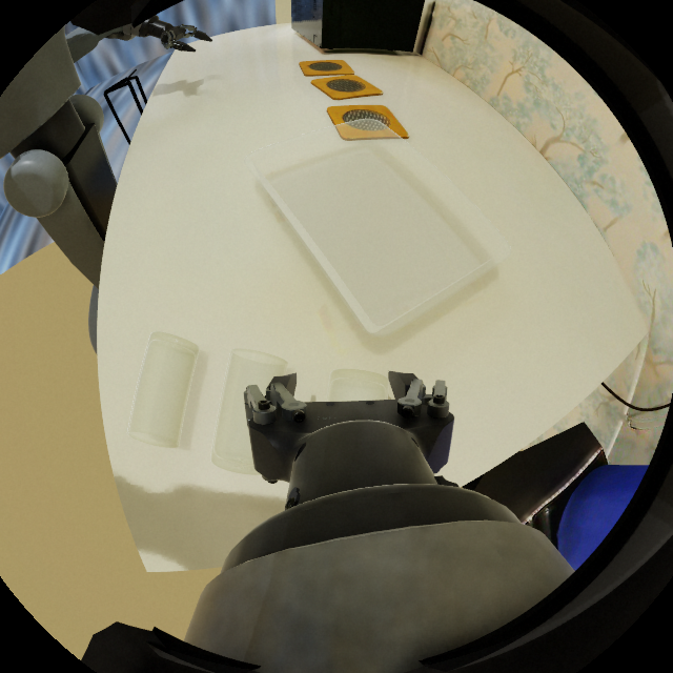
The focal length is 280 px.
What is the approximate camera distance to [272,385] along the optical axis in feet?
0.49

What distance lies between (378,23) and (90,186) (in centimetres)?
100.5

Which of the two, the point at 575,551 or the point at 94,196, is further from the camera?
the point at 94,196

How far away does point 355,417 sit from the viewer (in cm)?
12.2

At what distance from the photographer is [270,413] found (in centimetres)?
11.4

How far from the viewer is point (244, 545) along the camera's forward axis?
1.48 inches

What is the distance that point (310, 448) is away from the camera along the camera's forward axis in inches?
3.34

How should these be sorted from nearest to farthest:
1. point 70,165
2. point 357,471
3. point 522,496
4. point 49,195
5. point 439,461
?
point 357,471 < point 439,461 < point 49,195 < point 70,165 < point 522,496

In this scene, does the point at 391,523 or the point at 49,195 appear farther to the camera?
the point at 49,195

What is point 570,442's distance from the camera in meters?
0.52

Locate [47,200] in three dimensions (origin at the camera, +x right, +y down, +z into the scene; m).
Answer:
(-0.505, -0.238, 0.270)

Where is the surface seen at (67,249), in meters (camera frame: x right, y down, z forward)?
(-0.623, -0.201, 0.429)

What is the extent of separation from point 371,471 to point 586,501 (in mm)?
650

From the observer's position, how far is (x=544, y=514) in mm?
420

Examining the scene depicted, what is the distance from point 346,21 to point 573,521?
1.49 meters

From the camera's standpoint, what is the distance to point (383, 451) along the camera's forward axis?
2.82 inches

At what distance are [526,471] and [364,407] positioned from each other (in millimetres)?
663
